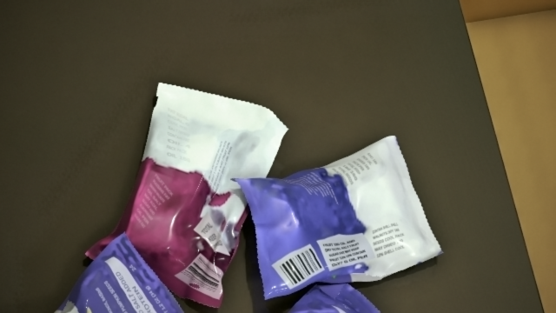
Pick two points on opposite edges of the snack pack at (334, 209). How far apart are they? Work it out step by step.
Actual span ~ 6.5 cm
Endpoints: (323, 166), (354, 281)
Span in pixels = sqrt((354 - 323)**2 + (281 - 166)**2) = 119 px
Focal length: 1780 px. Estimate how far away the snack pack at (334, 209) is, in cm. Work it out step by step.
Distance from the camera = focal length * actual span / span in pixels = 1780 * 6.5 / 119 = 97.2 cm
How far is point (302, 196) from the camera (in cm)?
91.8
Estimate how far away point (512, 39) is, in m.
1.193
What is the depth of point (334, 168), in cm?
94.4
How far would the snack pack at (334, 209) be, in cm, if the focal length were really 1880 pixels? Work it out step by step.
Distance from the camera = focal length * actual span / span in pixels = 1880 * 6.5 / 119 = 102.7 cm
